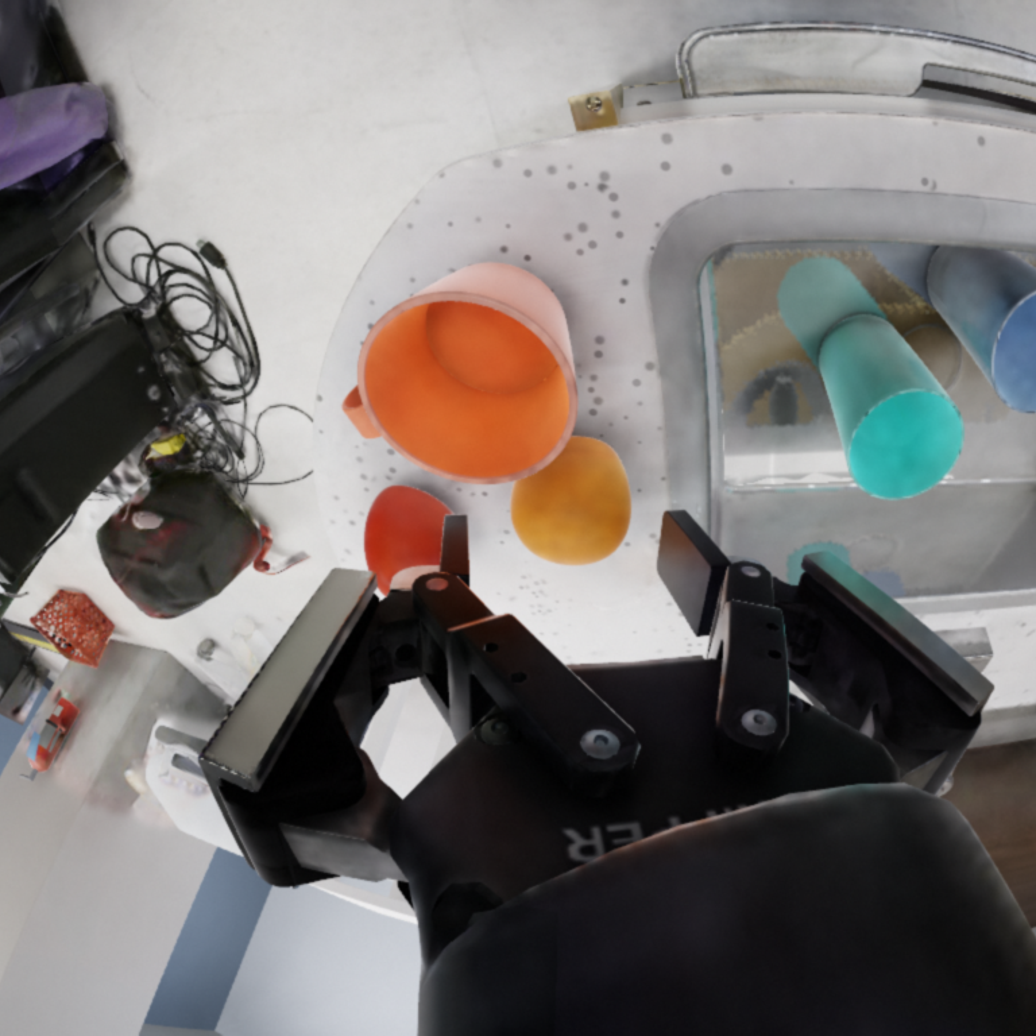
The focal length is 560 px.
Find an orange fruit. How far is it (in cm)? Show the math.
Location: (557, 520)
Edges: (526, 546), (624, 469)
Span in the image = sqrt((624 - 526)**2 + (546 - 469)**2) = 125 px
Actual span ~ 4.1 cm
Depth = focal length * actual span / span in the image = 560 * 4.1 / 125 = 18.4 cm
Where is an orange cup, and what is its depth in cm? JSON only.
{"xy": [476, 327], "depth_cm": 16.6}
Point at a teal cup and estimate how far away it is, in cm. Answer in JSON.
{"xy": [859, 378], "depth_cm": 15.9}
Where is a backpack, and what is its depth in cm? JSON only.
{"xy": [201, 521], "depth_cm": 105.1}
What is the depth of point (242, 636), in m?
1.62
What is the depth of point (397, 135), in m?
0.60
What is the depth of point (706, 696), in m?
0.09
